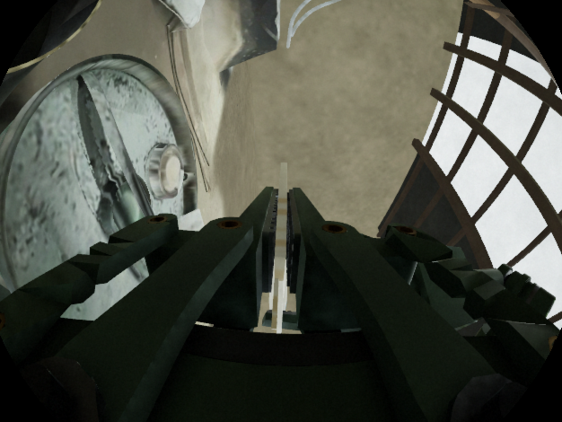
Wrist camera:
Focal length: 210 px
Which has more distance from the camera: the point at 412,369 or the point at 177,186?
(A) the point at 412,369
(B) the point at 177,186
=> B
Checking: how far is the point at 412,369 from the point at 102,276?
(A) 2.5 cm
(B) 4.5 cm
=> B
What's the camera's distance to the point at 128,118?
(A) 14.9 cm
(B) 37.8 cm
(C) 60.2 cm
(D) 23.7 cm
=> A
If you measured straight from the point at 128,118 to the point at 177,186 with a ruler, what would you get?
(A) 11.1 cm
(B) 3.7 cm
(C) 6.5 cm
=> A
What depth would a depth sensor at the camera report for the point at 102,276? [centimetres]
=> 2.6 cm
From the camera, how far is the point at 97,155?
(A) 11.8 cm
(B) 19.4 cm
=> A
How far into the scene is the point at 133,67, counting from the camera?
(A) 12.3 cm
(B) 25.9 cm
=> A
How far do you reckon the point at 133,67 is from the point at 196,391?
(A) 21.9 cm
(B) 46.2 cm
(C) 4.9 cm
(D) 10.3 cm
=> A
